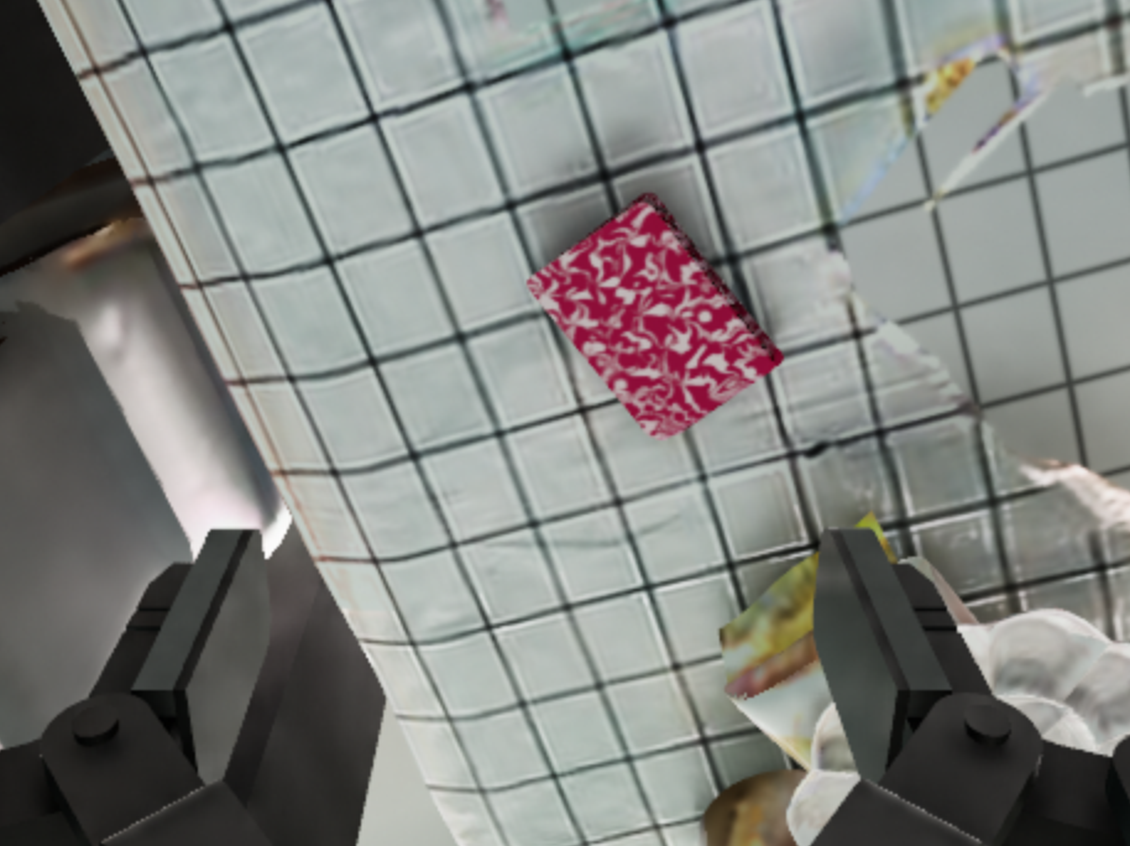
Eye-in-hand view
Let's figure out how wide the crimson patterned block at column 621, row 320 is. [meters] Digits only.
0.060
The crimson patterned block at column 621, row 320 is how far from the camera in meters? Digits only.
0.431
